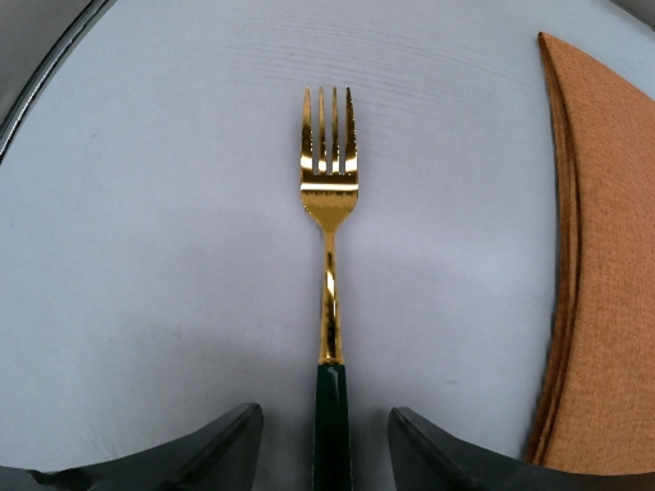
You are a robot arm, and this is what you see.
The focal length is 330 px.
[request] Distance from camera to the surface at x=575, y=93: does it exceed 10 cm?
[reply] Yes
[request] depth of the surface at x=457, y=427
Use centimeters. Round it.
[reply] 11 cm
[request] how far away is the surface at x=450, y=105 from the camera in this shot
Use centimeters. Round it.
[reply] 15 cm
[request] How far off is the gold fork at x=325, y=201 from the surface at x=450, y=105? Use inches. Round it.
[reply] 3 in
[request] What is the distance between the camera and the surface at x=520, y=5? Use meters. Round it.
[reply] 0.18 m
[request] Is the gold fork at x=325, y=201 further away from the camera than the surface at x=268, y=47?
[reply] No
